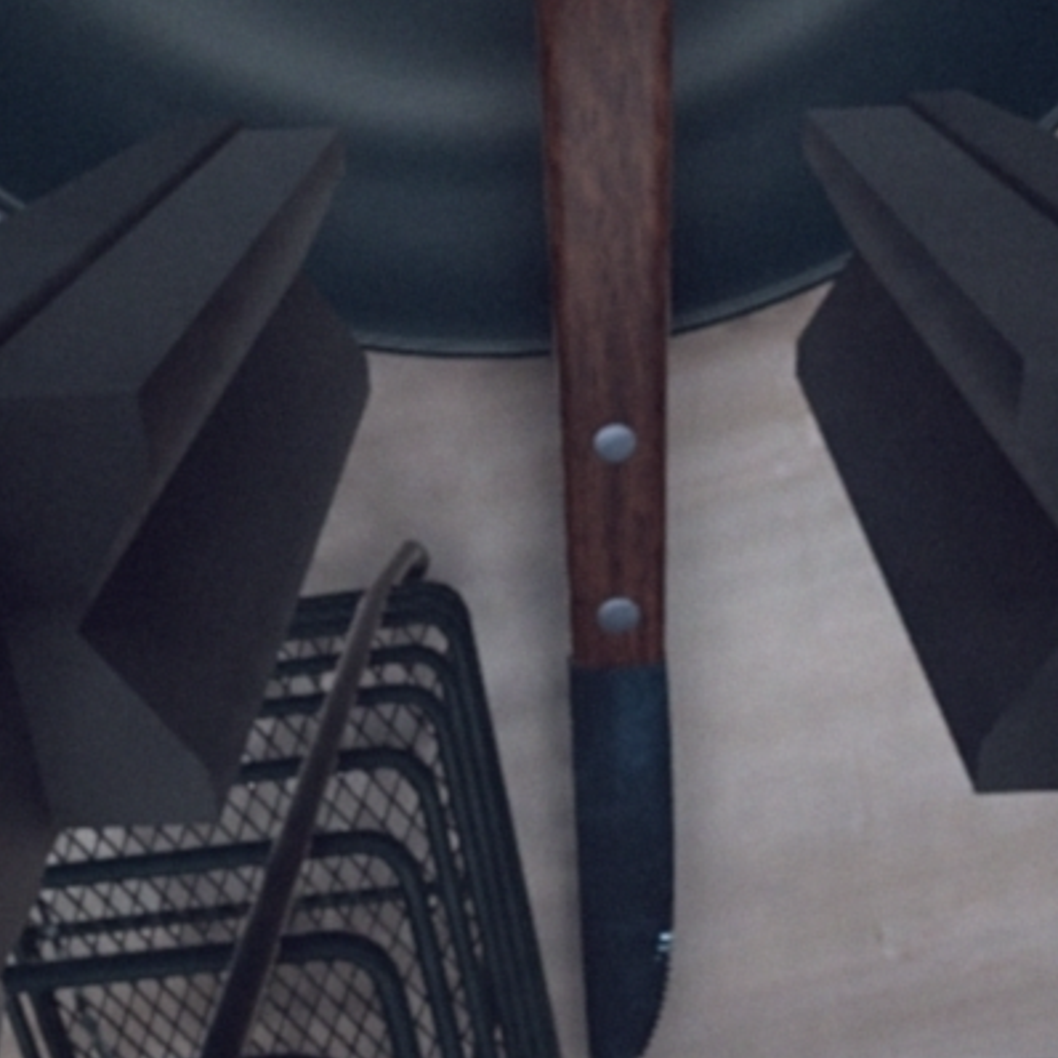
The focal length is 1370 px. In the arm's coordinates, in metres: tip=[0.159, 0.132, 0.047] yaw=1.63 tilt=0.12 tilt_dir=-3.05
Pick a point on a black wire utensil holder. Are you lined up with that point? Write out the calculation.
Black wire utensil holder: at (397, 594)
Spot straight below the gripper: (577, 184)
Error right in the picture ≈ -0.027 m
Error up in the picture ≈ -0.055 m
Picture right, in the arm's axes = (cos(yaw), sin(yaw)) = (cos(1.63), sin(1.63)) = (-0.059, 0.998)
Picture up, in the arm's axes = (-sin(yaw), cos(yaw)) = (-0.998, -0.059)
Move = error right × picture right + error up × picture up = -0.027 × (-0.059, 0.998) + (-0.055) × (-0.998, -0.059) = (0.056, -0.024) m
New position = tip + move = (0.159, 0.132) + (0.056, -0.024) = (0.215, 0.108) m
Length of the move = √(0.056² + (-0.024)²) = 0.061 m
Lined up (within 0.02 m)? 0.061 ≥ 0.02, so no
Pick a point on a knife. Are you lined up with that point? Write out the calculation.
Knife: at (626, 974)
Spot straight below the gripper: (577, 184)
Error right in the picture ≈ 0.003 m
Error up in the picture ≈ -0.136 m
Picture right, in the arm's axes = (cos(yaw), sin(yaw)) = (cos(1.63), sin(1.63)) = (-0.059, 0.998)
Picture up, in the arm's axes = (-sin(yaw), cos(yaw)) = (-0.998, -0.059)
Move = error right × picture right + error up × picture up = 0.003 × (-0.059, 0.998) + (-0.136) × (-0.998, -0.059) = (0.136, 0.011) m
New position = tip + move = (0.159, 0.132) + (0.136, 0.011) = (0.295, 0.143) m
Length of the move = √(0.136² + 0.011²) = 0.136 m
Lined up (within 0.02 m)? 0.136 ≥ 0.02, so no
